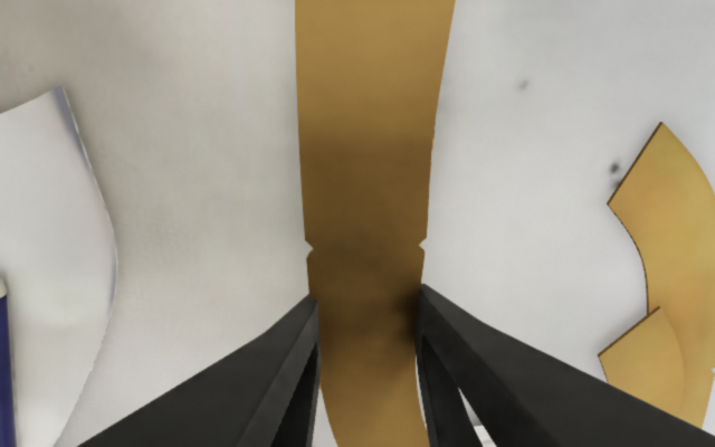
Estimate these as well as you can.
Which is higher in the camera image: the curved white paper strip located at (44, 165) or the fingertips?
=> the curved white paper strip located at (44, 165)
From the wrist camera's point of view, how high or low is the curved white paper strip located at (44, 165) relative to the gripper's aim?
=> up by 34 millimetres
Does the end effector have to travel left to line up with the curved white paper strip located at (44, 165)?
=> yes
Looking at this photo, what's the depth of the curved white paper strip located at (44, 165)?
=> 115 millimetres
